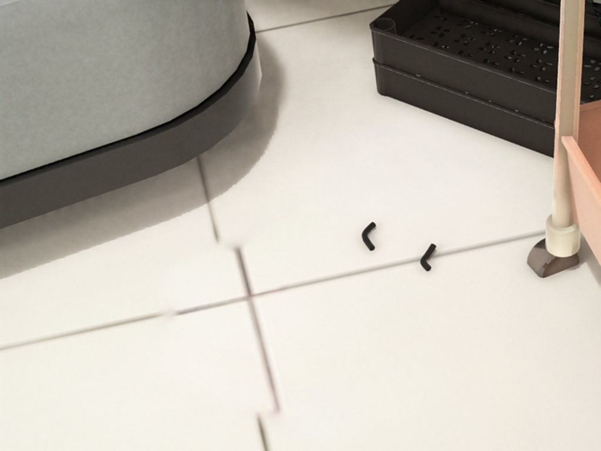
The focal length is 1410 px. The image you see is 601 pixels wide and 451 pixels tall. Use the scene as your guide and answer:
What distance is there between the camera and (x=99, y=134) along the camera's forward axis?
116.6cm

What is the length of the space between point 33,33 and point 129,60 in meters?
0.084

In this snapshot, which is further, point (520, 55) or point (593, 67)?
point (520, 55)

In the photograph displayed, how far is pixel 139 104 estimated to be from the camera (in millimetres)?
1165

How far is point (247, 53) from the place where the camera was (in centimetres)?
126.2

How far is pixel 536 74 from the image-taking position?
129.8 cm

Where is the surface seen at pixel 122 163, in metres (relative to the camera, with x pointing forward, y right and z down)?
(1.187, -0.150, -0.052)

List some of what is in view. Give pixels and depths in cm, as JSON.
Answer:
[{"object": "black tray", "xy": [497, 118], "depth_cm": 128.3}]

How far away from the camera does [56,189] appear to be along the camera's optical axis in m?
1.175

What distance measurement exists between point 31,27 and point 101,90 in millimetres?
82

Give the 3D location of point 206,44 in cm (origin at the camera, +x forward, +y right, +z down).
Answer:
(118.4, -7.9, -15.2)

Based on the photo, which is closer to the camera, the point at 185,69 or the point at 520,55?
the point at 185,69

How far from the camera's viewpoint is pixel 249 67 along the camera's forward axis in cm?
125.4

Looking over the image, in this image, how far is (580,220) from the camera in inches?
43.29

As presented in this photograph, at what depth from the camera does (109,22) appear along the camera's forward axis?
1.109 metres

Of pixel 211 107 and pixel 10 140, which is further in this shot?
pixel 211 107

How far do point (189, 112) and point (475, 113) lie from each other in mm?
274

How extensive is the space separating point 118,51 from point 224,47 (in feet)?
0.380
